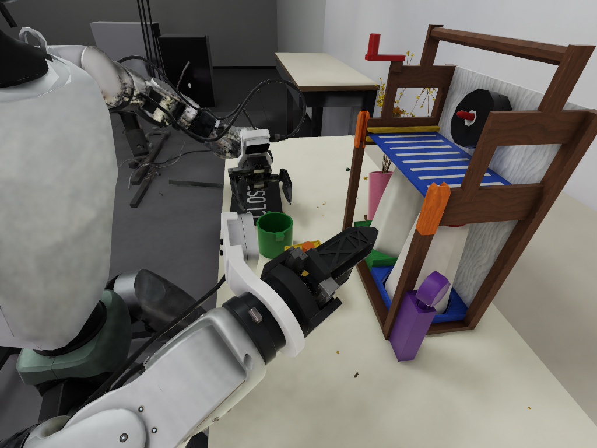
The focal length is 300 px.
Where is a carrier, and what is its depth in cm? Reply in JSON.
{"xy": [501, 219], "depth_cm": 29.1}
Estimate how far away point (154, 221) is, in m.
1.859
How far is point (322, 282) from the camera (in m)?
0.213
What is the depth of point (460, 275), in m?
0.409
